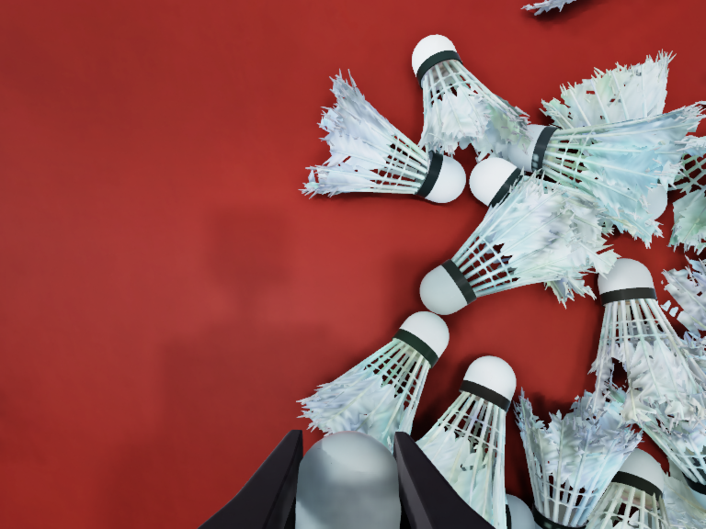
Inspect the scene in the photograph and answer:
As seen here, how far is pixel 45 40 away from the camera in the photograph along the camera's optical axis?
0.262 metres

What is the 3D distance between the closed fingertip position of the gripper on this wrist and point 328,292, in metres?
0.144

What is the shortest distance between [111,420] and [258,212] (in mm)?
140

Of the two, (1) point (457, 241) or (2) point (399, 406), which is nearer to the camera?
(2) point (399, 406)

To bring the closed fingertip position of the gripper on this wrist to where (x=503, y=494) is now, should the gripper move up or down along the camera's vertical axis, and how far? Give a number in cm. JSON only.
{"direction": "down", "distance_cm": 6.4}

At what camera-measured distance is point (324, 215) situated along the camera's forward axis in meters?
0.254

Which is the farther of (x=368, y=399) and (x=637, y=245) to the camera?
(x=637, y=245)

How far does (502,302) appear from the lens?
251 mm

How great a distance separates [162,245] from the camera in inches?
9.82

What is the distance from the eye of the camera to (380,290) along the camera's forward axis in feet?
0.820

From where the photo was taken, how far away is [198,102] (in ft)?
0.853

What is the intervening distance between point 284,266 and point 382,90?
12.3 cm

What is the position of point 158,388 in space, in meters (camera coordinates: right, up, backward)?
(-0.108, -0.069, -0.240)

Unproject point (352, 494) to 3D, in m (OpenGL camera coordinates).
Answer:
(0.000, -0.047, -0.089)

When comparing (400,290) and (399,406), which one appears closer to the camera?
(399,406)

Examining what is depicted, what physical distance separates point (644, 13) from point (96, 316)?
381mm

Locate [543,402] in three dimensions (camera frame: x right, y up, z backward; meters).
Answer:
(0.108, -0.078, -0.245)

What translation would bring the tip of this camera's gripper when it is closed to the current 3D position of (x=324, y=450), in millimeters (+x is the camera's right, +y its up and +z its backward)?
(-5, 5, 12)

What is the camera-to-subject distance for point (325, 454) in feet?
0.315

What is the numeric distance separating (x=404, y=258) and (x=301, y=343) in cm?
7.6

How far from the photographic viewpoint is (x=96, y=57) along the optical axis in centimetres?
26.2

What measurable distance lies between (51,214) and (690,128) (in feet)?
1.065

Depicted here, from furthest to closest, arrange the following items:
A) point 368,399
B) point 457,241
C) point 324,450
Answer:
point 457,241
point 368,399
point 324,450

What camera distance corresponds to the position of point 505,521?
202mm

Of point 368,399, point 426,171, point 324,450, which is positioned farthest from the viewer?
point 426,171

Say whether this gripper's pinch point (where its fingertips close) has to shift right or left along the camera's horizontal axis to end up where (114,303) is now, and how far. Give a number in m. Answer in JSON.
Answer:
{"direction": "left", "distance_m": 0.133}

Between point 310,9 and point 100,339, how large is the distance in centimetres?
23.2
